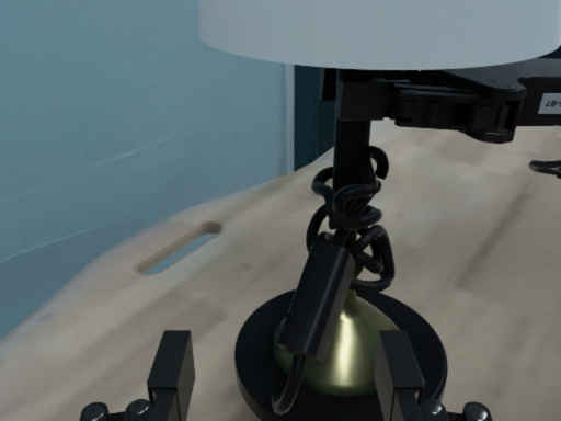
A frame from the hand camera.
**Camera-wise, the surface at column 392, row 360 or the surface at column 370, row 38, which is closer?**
the surface at column 392, row 360

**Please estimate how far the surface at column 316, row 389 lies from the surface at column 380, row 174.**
approx. 12.7 centimeters

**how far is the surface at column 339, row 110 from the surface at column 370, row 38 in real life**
approx. 7.2 centimeters

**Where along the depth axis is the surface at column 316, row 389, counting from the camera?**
approx. 30.2 centimeters

